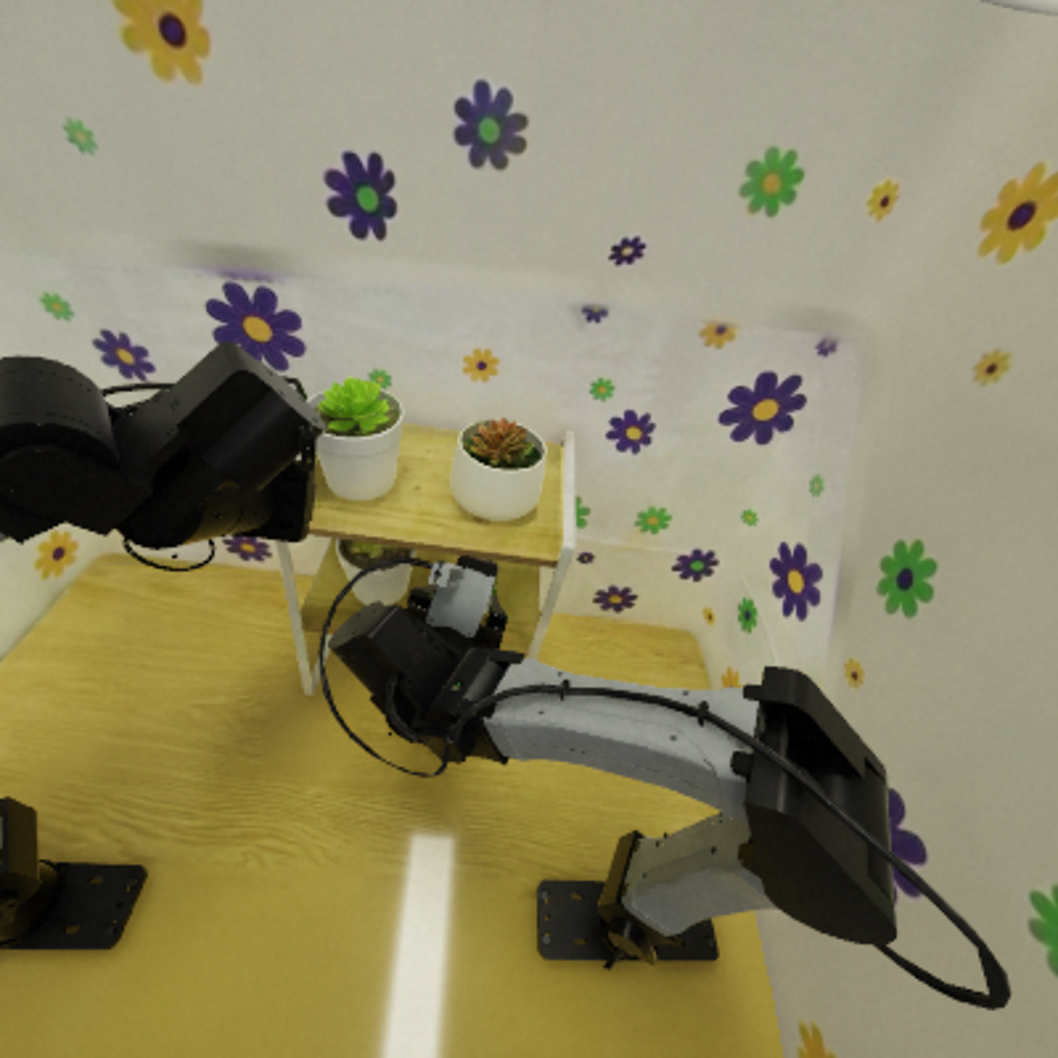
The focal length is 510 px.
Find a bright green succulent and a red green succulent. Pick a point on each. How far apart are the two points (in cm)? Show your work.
Bright green succulent: pixel (368, 448), depth ≈ 46.8 cm
Red green succulent: pixel (488, 448), depth ≈ 50.4 cm
Difference across the image ≈ 10.8 cm
Depth difference = 50.4 - 46.8 = 3.6 cm
Total distance = √(difference across the image² + depth difference²) = √(10.8² + 3.6²) = 11.4 cm
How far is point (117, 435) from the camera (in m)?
0.296
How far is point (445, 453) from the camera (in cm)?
60.2
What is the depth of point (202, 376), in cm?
28.5
